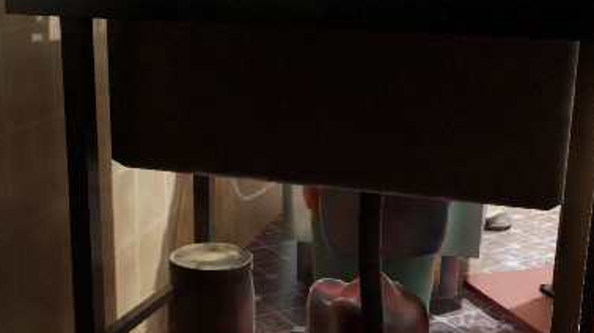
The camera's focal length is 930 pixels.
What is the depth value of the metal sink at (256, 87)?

1.29 meters

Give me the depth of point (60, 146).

1.54 meters

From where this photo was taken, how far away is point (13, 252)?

1.43 meters

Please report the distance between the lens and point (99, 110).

1.67 meters

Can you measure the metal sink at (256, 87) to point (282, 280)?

1.15 meters

